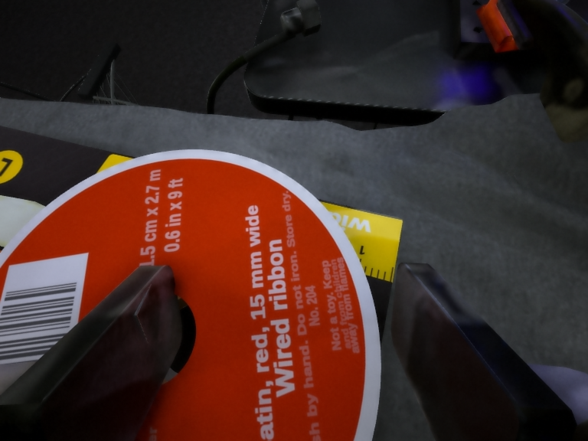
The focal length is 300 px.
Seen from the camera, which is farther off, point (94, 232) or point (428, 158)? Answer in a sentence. Measured from the camera, the farther of point (94, 232) and point (428, 158) is point (428, 158).
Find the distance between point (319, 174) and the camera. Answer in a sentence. Point (319, 174) is at a depth of 0.174 m.
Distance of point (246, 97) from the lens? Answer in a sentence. The camera is separated from point (246, 97) by 1.158 m.
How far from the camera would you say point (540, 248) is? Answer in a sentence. Seen from the camera, point (540, 248) lies at a depth of 0.148 m.
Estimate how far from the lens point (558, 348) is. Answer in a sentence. Along the camera's viewing axis, point (558, 348) is 0.131 m out.
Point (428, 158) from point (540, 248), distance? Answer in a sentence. The distance from point (428, 158) to point (540, 248) is 0.071 m.
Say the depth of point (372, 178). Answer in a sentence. Looking through the camera, point (372, 178) is about 0.170 m away.
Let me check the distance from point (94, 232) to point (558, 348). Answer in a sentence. Taking depth into account, point (94, 232) and point (558, 348) are 0.185 m apart.
